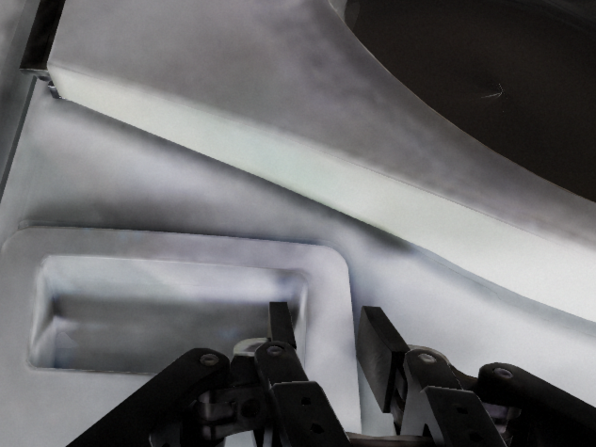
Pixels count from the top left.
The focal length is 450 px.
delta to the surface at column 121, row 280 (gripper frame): Left 8.0 cm, then up 1.3 cm, then forward 1.4 cm.
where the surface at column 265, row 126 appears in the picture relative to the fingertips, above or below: Above.
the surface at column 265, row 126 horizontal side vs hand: Left.
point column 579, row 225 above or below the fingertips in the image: Above.
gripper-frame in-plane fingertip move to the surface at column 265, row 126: Left 2.2 cm, then up 7.4 cm.
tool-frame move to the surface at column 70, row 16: Left 11.0 cm, then up 12.2 cm, then forward 6.8 cm.
